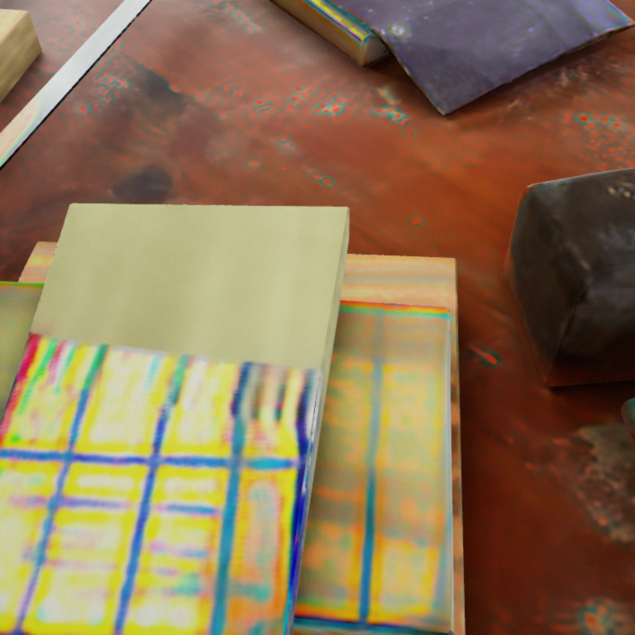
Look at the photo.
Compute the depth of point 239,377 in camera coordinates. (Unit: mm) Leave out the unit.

142

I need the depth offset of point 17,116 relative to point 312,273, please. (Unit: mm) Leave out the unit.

97

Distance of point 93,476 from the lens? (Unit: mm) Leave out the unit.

130

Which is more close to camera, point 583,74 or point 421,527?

point 421,527

